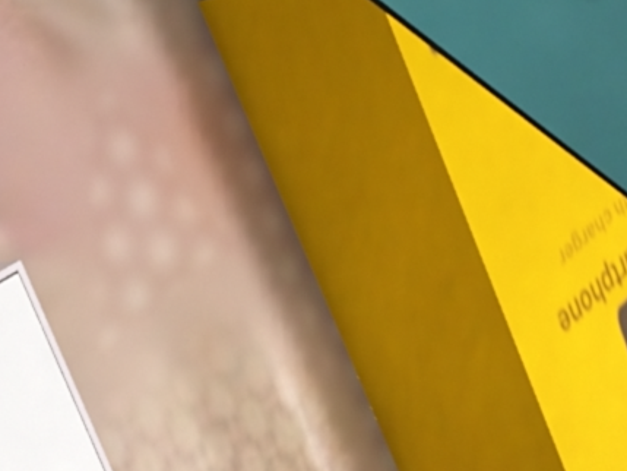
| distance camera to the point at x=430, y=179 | 38.8 centimeters. |
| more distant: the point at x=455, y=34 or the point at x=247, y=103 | The point at x=247, y=103. |
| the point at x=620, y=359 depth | 42.3 centimeters. |
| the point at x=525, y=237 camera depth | 40.0 centimeters. |
